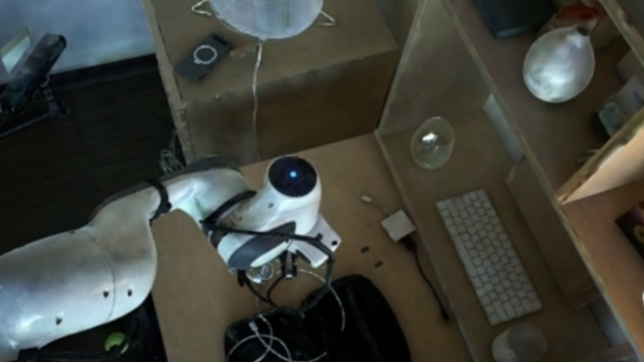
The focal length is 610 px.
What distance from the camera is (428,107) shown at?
4.340 ft

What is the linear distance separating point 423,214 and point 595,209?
517 millimetres

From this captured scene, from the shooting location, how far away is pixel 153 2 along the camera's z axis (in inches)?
61.07

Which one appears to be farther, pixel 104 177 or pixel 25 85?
pixel 104 177

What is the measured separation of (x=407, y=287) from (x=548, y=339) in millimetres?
289

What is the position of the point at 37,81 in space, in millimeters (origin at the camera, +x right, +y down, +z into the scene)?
(-495, -172, 1063)

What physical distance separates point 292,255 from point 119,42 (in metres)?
1.406

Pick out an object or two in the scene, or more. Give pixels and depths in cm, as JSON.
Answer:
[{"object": "white keyboard", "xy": [491, 246], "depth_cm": 125.8}, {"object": "white charging cable", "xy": [250, 322], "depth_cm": 115.4}, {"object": "white round vase", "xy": [564, 62], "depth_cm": 78.7}, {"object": "drinking glass", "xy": [428, 152], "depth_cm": 126.0}]

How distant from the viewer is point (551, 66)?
0.796 meters

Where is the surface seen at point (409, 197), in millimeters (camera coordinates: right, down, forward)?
(186, 36, 1301)

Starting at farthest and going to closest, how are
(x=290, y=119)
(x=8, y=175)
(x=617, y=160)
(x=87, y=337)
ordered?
(x=8, y=175)
(x=87, y=337)
(x=290, y=119)
(x=617, y=160)

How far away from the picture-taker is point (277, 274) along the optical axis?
48.05 inches

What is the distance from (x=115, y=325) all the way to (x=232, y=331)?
2.890 ft

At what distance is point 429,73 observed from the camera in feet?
3.909

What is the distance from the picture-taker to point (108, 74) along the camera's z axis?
7.358 feet

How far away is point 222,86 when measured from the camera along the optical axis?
1.448 metres

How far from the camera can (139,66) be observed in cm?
226.1

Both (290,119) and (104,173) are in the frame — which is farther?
(104,173)
